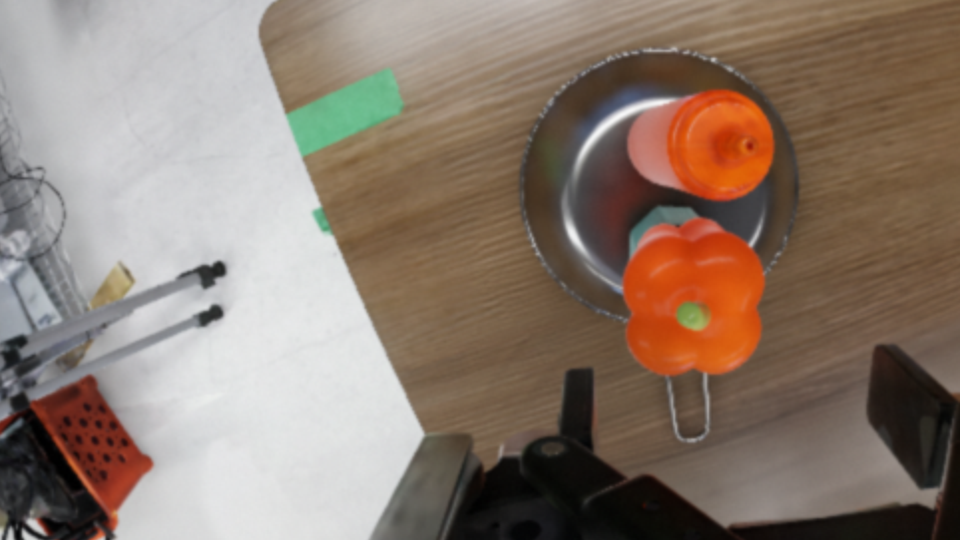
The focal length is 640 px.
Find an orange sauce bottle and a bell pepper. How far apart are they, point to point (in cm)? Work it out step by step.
Orange sauce bottle: pixel (670, 134), depth: about 18.7 cm
Bell pepper: pixel (694, 307), depth: about 17.4 cm
Difference across the image: about 5.2 cm
Depth difference = 18.7 - 17.4 = 1.3 cm
Total distance = sqrt(difference across the image^2 + depth difference^2) = sqrt(5.2^2 + 1.3^2) = 5.4 cm
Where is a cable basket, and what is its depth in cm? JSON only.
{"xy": [56, 457], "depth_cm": 101.3}
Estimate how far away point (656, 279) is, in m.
0.190
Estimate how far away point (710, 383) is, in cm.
33.2
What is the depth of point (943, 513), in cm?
7.8
